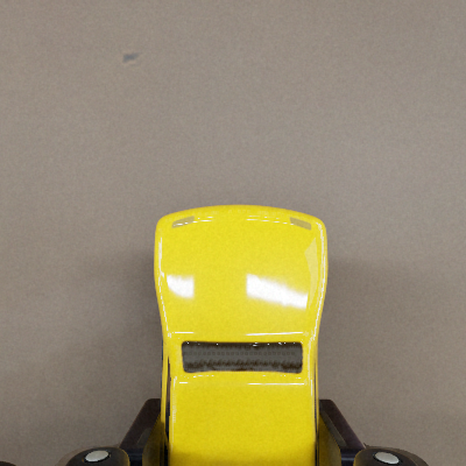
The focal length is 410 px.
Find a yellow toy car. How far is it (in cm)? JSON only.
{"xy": [239, 274], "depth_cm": 10.2}
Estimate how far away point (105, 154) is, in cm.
17.8
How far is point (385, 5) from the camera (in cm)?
18.6
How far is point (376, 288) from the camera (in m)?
0.18
